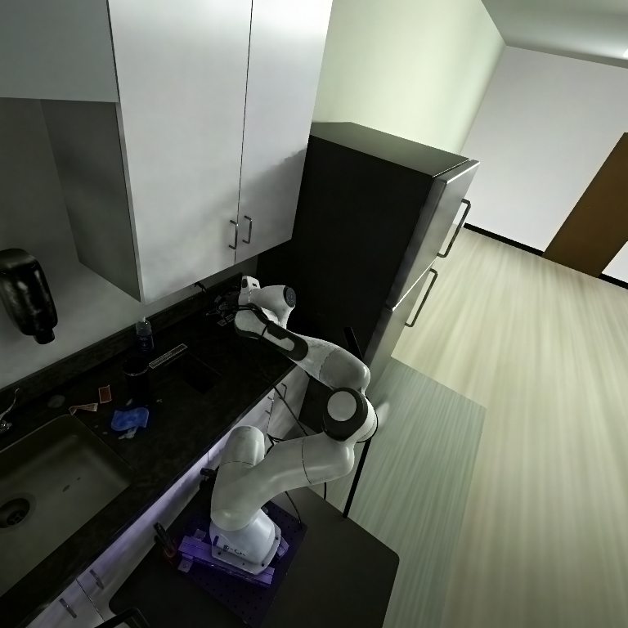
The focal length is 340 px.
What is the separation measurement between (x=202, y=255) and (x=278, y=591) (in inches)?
42.32

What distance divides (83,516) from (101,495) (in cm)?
7.0

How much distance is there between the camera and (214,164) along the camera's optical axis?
3.305 feet

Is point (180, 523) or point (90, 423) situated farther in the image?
point (90, 423)

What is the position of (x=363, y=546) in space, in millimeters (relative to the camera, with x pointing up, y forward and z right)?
(-795, 1150, 169)

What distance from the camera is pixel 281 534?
1118mm

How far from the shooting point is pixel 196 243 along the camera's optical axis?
3.589 ft

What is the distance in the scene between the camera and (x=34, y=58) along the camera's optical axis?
0.572m

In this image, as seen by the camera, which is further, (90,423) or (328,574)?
(90,423)

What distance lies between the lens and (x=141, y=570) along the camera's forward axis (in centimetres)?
98.3

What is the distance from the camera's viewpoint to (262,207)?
1.302 meters

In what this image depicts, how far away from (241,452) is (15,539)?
79.6 cm

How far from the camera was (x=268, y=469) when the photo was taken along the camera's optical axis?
0.789 m

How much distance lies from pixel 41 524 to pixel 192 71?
4.531 ft

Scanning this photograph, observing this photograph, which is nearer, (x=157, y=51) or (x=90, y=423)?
(x=157, y=51)

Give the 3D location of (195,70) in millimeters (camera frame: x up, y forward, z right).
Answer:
(595, 823, -289)

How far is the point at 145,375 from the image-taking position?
1.228 meters
